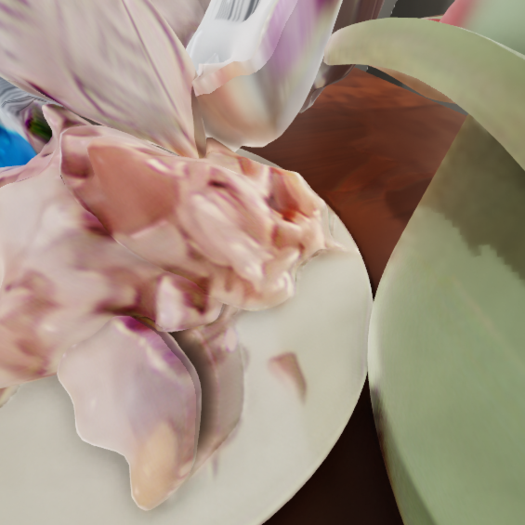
Q1. ok so the pale chicken trimming at (123, 389) and the fatty chicken trimming at (229, 249), which one is further away from the camera in this shot
A1. the fatty chicken trimming

Q2. Quick question, how long is the fatty chicken trimming at (229, 249)?
A2. 4.3 inches

